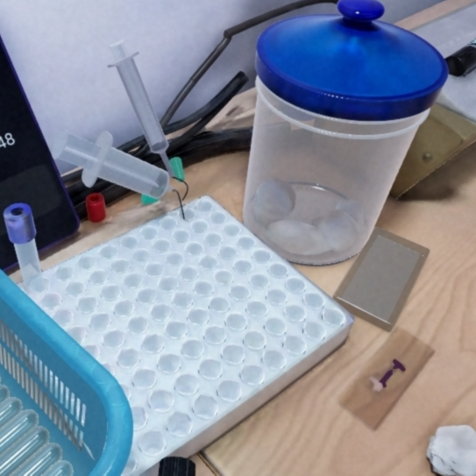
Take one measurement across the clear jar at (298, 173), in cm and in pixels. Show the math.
True size ≈ 9.4 cm
Edges: (248, 164), (389, 191)
Apparent size = √((389 - 248)² + (191 - 164)²) = 144 px
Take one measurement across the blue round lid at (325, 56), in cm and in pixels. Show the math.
True size ≈ 11.2 cm
Edges: (256, 53), (445, 62)
Apparent size = √((445 - 256)² + (62 - 53)²) = 189 px
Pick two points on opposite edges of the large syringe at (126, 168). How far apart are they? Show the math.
True size ≈ 7.8 cm
Edges: (53, 144), (169, 183)
Apparent size = √((169 - 53)² + (183 - 144)²) = 122 px
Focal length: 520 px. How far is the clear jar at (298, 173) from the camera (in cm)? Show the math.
Distance = focal length · true size / apparent size = 520 · 9.4 / 144 = 33.9 cm
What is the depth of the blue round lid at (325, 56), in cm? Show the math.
Distance = focal length · true size / apparent size = 520 · 11.2 / 189 = 30.8 cm
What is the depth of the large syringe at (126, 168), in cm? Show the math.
Distance = focal length · true size / apparent size = 520 · 7.8 / 122 = 33.2 cm
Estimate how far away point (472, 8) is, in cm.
54.3
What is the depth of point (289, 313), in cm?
32.9
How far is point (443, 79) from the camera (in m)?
0.293
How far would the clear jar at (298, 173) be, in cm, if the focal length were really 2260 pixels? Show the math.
Distance = focal length · true size / apparent size = 2260 · 9.4 / 144 = 147.5 cm
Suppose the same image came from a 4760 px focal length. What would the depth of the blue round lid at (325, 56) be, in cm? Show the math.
Distance = focal length · true size / apparent size = 4760 · 11.2 / 189 = 282.1 cm
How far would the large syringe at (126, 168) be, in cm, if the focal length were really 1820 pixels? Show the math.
Distance = focal length · true size / apparent size = 1820 · 7.8 / 122 = 116.4 cm
